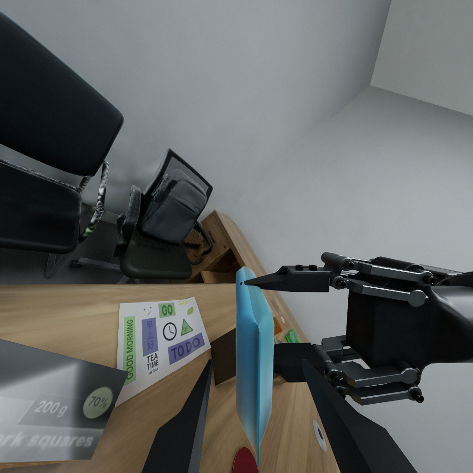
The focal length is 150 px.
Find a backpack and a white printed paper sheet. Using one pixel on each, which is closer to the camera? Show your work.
Backpack: at (172, 211), depth ~ 90.2 cm
White printed paper sheet: at (162, 340), depth ~ 31.2 cm
Comparison: 31.2 < 90.2
Answer: white printed paper sheet
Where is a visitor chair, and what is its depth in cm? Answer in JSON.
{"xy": [33, 119], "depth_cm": 58.1}
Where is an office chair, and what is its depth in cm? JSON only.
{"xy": [166, 257], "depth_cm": 94.4}
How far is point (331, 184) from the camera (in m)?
1.363
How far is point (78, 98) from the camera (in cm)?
62.4
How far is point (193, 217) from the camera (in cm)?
102.9
